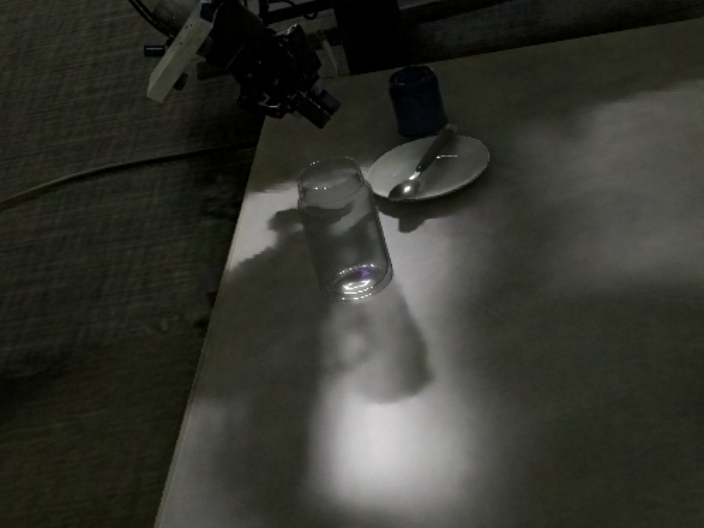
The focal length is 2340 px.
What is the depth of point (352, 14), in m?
3.08
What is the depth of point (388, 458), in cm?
217.8
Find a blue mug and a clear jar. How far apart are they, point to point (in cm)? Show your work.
Blue mug: pixel (423, 110), depth: about 269.6 cm
Clear jar: pixel (343, 196), depth: about 237.8 cm
Gap in the image plane: about 14.4 cm
Depth gap = 269.6 - 237.8 = 31.8 cm
Straight-line distance = sqrt(gap in the image plane^2 + depth gap^2) = sqrt(14.4^2 + 31.8^2) = 34.9 cm
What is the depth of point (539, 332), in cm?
229.7
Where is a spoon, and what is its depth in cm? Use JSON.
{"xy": [440, 143], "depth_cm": 263.6}
